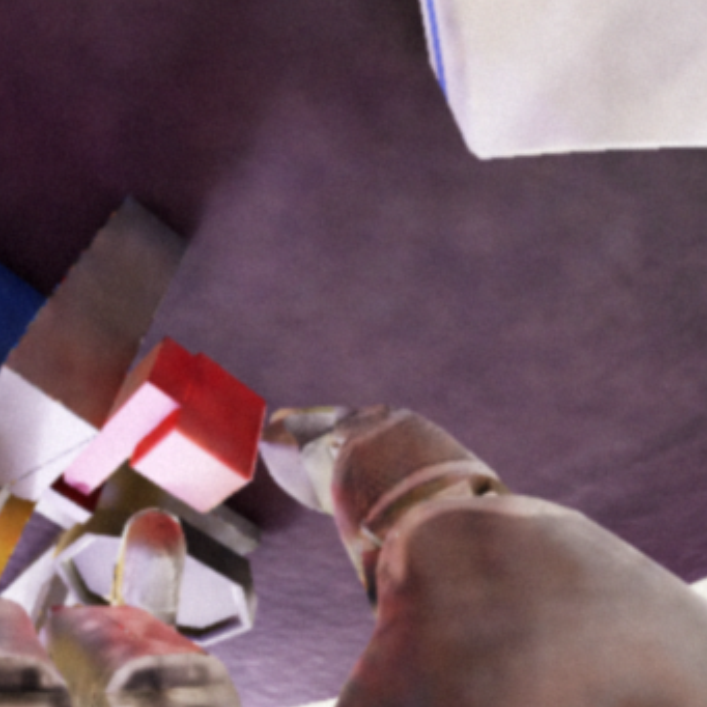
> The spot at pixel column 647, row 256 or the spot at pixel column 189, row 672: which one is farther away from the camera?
The spot at pixel column 647, row 256
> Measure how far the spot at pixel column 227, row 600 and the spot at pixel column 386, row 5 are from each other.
20.9 centimeters
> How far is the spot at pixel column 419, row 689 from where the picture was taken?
4.9 centimeters
